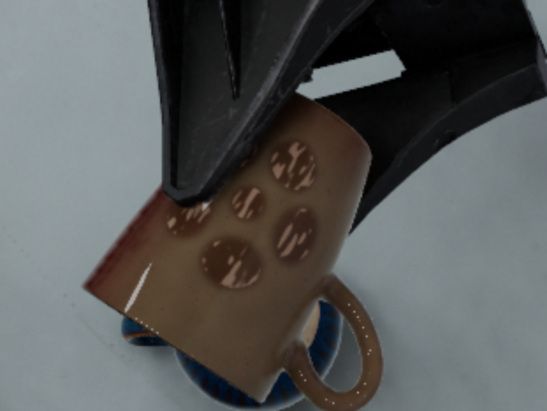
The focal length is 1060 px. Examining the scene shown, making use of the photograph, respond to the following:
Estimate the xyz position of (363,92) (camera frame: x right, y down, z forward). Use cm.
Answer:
(3.3, -4.1, 38.9)

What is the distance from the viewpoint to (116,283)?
31.2 centimetres

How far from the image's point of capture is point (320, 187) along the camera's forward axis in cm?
32.0

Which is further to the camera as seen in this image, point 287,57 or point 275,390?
point 275,390

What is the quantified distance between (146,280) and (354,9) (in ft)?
0.33

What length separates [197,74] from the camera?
33.0cm

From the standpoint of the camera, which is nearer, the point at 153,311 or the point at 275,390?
the point at 153,311

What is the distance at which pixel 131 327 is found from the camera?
52.3 cm

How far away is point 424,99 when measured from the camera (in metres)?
0.37

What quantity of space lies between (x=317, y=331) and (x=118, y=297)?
205 mm

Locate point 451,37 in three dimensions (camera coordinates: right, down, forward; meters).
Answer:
(0.061, -0.058, 0.369)

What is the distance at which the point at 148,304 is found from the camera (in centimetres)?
30.4

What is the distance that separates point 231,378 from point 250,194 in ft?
0.18

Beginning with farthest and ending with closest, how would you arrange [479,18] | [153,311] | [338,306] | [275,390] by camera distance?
[275,390] → [479,18] → [338,306] → [153,311]

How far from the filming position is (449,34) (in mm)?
367

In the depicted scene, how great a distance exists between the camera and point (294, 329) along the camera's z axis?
0.32m

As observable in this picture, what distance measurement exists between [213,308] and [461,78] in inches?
5.18
